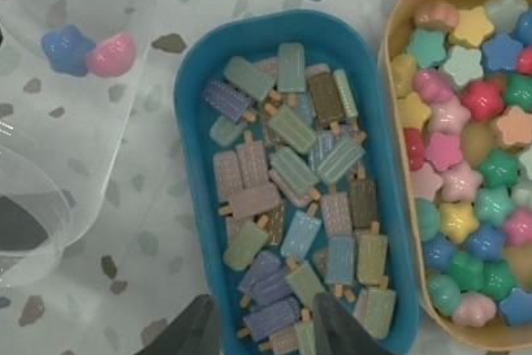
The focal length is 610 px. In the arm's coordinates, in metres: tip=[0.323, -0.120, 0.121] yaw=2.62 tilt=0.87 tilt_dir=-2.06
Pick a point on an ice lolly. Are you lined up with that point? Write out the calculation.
Ice lolly: pixel (285, 340)
Where the gripper would land if it went straight down: (285, 253)
Gap right in the image: about -0.003 m
Gap up in the image: about -0.048 m
Image right, in the arm's axes = (cos(yaw), sin(yaw)) = (cos(2.62), sin(2.62)) = (-0.867, 0.498)
Image up, in the arm's axes = (-sin(yaw), cos(yaw)) = (-0.498, -0.867)
Move = gap right * image right + gap up * image up = -0.003 * (-0.867, 0.498) + (-0.048) * (-0.498, -0.867) = (0.027, 0.040) m
New position = tip + move = (0.323, -0.120) + (0.027, 0.040) = (0.350, -0.080) m
Distance to move = sqrt(0.027^2 + 0.040^2) = 0.048 m
Lined up (within 0.02 m)? 0.048 >= 0.02, so no
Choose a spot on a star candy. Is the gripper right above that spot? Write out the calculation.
Star candy: pixel (504, 277)
Where the gripper would land if it went straight down: (285, 253)
Gap right in the image: about 0.115 m
Gap up in the image: about -0.018 m
Image right, in the arm's axes = (cos(yaw), sin(yaw)) = (cos(2.62), sin(2.62)) = (-0.867, 0.498)
Image up, in the arm's axes = (-sin(yaw), cos(yaw)) = (-0.498, -0.867)
Move = gap right * image right + gap up * image up = 0.115 * (-0.867, 0.498) + (-0.018) * (-0.498, -0.867) = (-0.091, 0.073) m
New position = tip + move = (0.323, -0.120) + (-0.091, 0.073) = (0.232, -0.047) m
Distance to move = sqrt((-0.091)^2 + 0.073^2) = 0.117 m
Lined up (within 0.02 m)? 0.117 >= 0.02, so no
